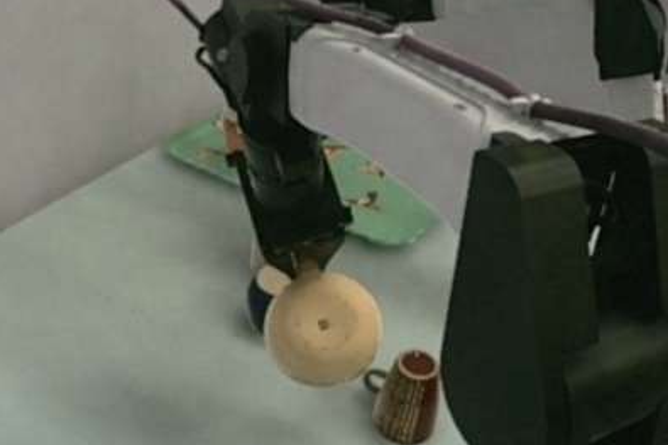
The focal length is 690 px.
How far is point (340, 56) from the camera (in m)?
0.346
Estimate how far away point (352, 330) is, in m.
0.575
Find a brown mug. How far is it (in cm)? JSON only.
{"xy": [420, 408], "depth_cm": 68.4}
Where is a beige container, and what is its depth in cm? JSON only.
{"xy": [320, 312], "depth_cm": 57.5}
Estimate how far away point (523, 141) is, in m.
0.245
